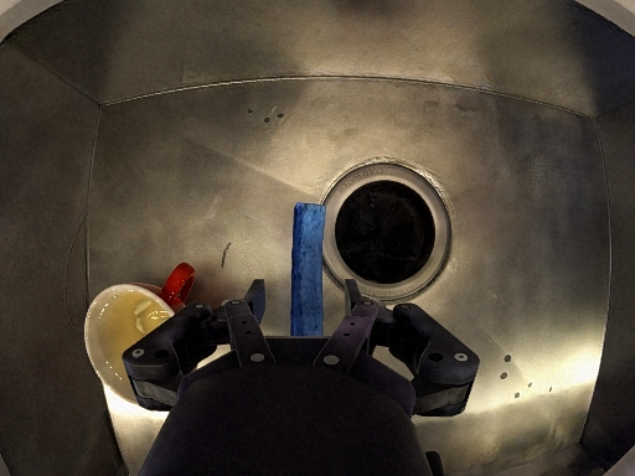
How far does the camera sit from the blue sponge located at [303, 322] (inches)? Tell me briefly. 6.8 inches.
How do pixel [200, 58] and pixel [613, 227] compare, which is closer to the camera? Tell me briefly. Should be pixel [200, 58].
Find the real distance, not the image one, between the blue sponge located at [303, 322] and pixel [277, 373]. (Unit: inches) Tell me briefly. Close to 4.4 inches.
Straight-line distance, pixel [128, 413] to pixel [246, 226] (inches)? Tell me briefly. About 9.1 inches.
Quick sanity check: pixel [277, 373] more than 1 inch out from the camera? yes
